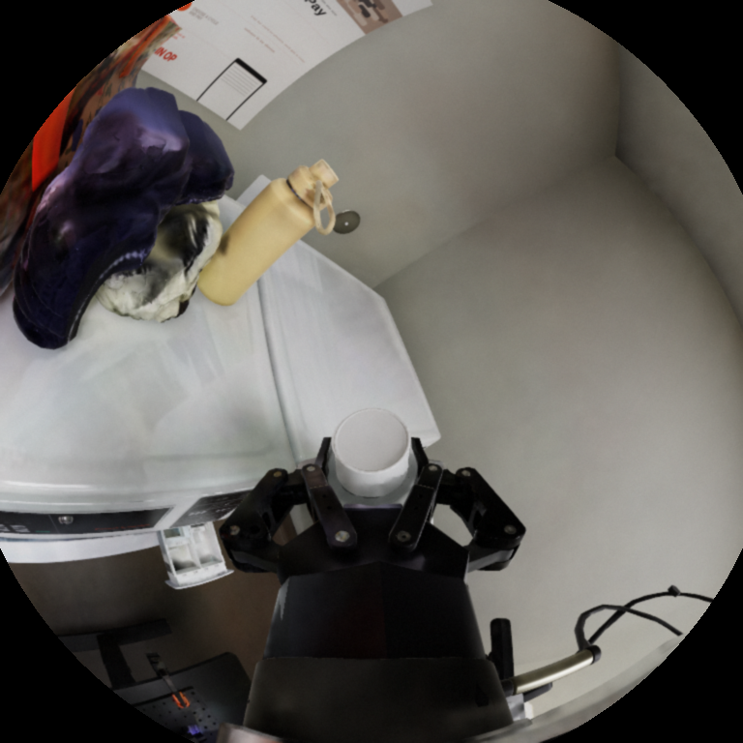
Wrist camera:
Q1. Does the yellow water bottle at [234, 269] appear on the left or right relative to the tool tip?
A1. Left

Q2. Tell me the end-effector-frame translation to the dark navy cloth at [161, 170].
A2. Left by 20.8 centimeters, up by 25.1 centimeters, forward by 4.2 centimeters

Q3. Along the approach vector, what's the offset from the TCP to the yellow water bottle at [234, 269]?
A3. 19.4 centimeters

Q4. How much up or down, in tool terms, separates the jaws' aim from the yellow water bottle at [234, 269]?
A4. Up by 15.0 centimeters

